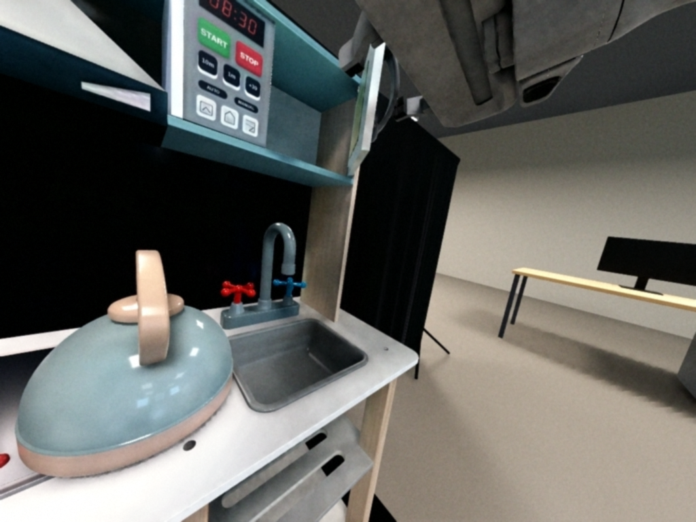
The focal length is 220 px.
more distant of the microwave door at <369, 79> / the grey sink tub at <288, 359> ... the grey sink tub
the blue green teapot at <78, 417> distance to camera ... 13.0cm
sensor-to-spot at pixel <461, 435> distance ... 111.6cm
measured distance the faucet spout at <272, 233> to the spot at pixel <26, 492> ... 28.5cm
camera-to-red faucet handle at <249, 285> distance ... 35.4cm
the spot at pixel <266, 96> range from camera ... 24.4cm
